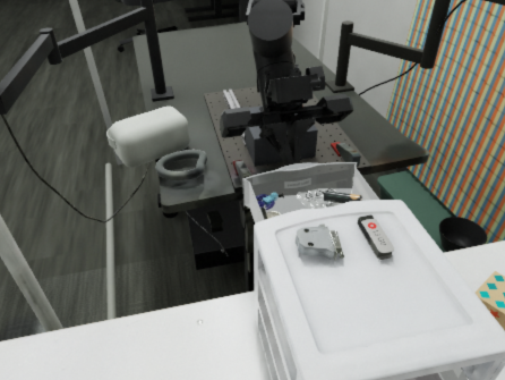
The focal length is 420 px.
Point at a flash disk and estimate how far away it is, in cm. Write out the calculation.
Pixel: (376, 242)
Endpoints: (363, 216), (388, 258)
Apparent size = √((388 - 363)² + (258 - 216)²) = 49 px
Actual size ≈ 5.3 cm
Depth = focal length × actual size / apparent size = 420 × 5.3 / 49 = 45.4 cm
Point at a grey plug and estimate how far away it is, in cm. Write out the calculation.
Pixel: (322, 238)
Endpoints: (298, 248), (339, 240)
Apparent size = √((339 - 298)² + (248 - 240)²) = 42 px
Actual size ≈ 4.4 cm
Depth = focal length × actual size / apparent size = 420 × 4.4 / 42 = 44.0 cm
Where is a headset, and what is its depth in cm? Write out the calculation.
Pixel: (137, 131)
Endpoints: (121, 159), (190, 139)
Apparent size = √((190 - 121)² + (159 - 139)²) = 72 px
Actual size ≈ 16.7 cm
Depth = focal length × actual size / apparent size = 420 × 16.7 / 72 = 97.4 cm
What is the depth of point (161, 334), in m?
0.560
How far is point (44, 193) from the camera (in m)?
2.188
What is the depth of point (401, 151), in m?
0.964
